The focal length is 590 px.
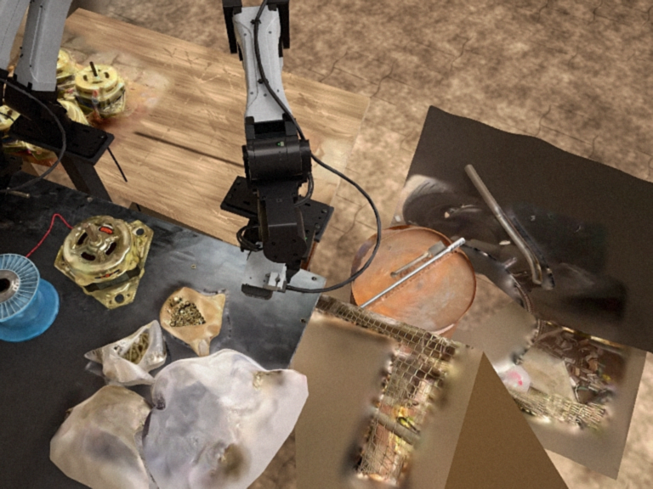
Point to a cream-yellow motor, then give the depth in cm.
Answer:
(111, 96), 154.1 cm

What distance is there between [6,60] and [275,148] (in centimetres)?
59.6

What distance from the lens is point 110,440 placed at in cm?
90.0

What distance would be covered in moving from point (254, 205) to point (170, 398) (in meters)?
0.408

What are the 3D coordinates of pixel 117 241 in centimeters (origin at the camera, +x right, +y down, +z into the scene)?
(-36.1, -0.5, 102.6)

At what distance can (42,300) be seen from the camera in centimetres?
104.7

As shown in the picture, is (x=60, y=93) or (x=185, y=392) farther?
(x=60, y=93)

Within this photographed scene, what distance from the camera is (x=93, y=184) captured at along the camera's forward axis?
1.393m

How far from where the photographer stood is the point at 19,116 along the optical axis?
1.261 metres

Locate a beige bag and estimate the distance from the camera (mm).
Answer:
[102,429], 910 mm

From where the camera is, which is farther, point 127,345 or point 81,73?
point 81,73

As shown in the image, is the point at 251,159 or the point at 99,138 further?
the point at 99,138

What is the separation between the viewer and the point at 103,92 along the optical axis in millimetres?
1525

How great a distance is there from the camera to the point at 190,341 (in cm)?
100.8

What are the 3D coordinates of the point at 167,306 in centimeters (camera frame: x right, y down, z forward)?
(-27.9, 10.8, 104.2)

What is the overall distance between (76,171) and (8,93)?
0.243 meters

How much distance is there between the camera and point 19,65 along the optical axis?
1.100m

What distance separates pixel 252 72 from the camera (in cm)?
77.7

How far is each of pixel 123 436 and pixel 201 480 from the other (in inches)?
5.87
